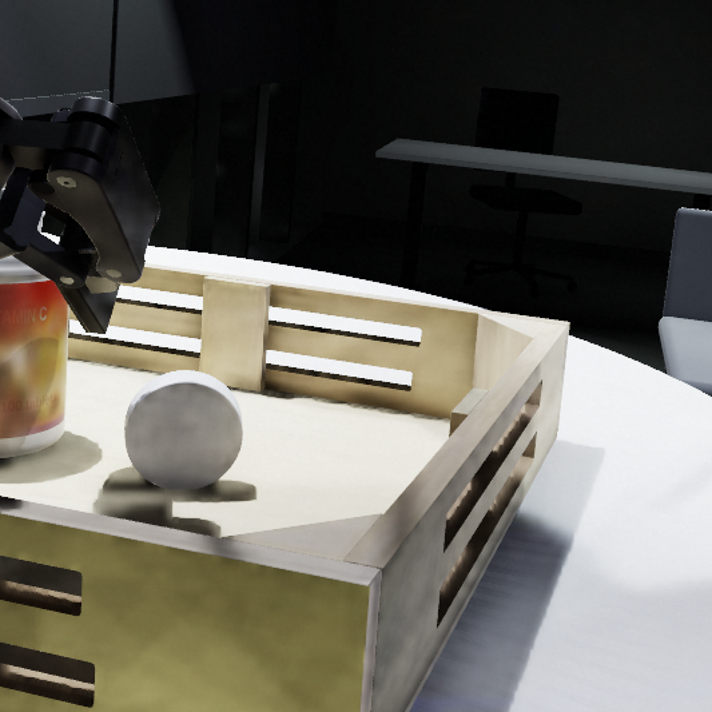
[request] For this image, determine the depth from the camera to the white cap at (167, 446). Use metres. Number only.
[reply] 0.404
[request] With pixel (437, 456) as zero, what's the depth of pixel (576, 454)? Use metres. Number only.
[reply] 0.174
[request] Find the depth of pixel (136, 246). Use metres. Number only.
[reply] 0.362
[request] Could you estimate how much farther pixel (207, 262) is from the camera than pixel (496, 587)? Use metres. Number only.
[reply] 0.491
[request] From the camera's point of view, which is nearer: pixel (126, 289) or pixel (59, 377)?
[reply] pixel (59, 377)
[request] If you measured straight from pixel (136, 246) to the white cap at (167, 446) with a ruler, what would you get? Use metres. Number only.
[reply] 0.077
